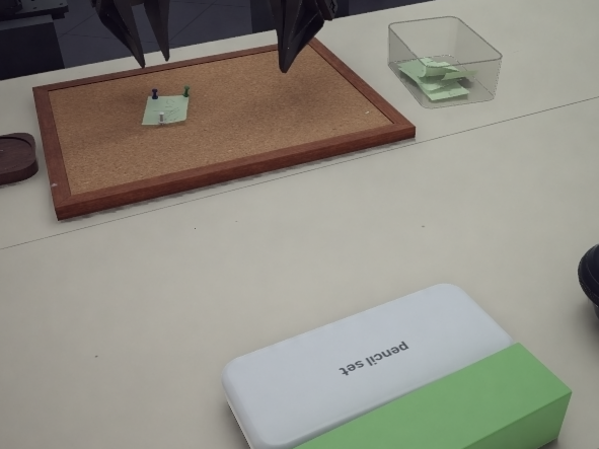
> Find the distance between the surface at (435,248) and the camera. Answer in centimeters. Number only.
63.0
> Report the depth value at the green note near (177,104). Answer in centimeters. Number only.
84.9
> What distance is the surface at (413,184) from the camera at? Answer in centimeters. Number only.
71.6
> Estimate how far from the lens the surface at (419,262) is. Answer in centimeters. Number only.
61.5
> Say which is nearer to the lens: the surface at (374,394) or the clear box near (461,76).
surface at (374,394)
